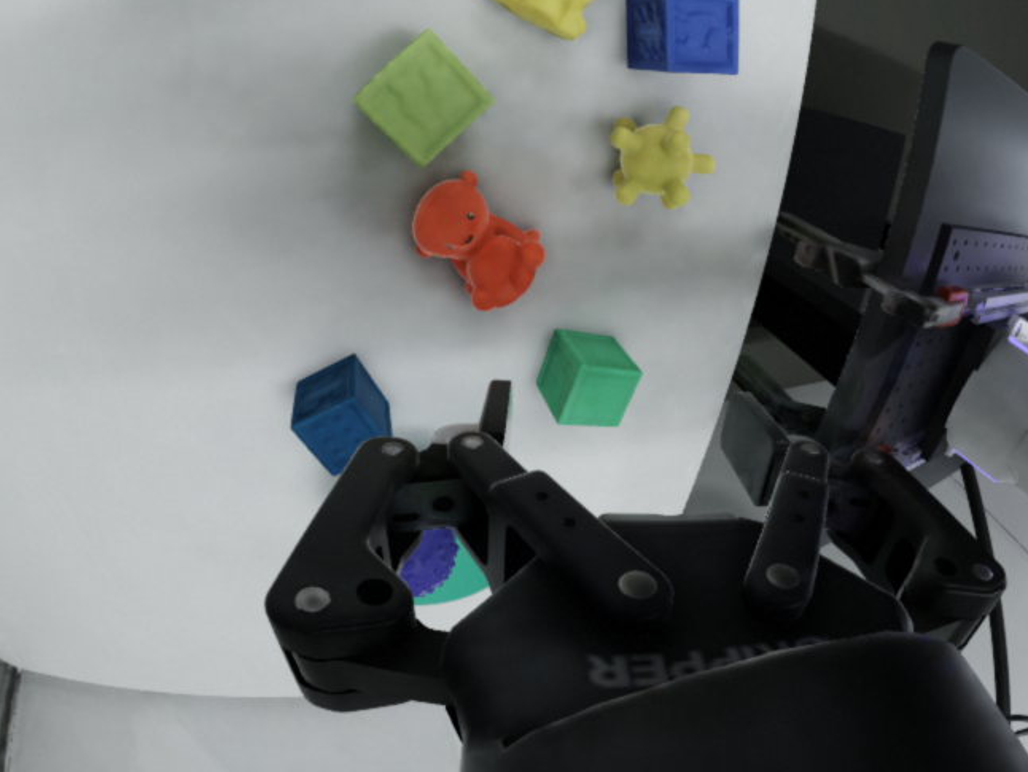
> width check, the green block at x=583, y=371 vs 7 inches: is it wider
No.
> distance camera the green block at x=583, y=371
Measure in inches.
14 inches.
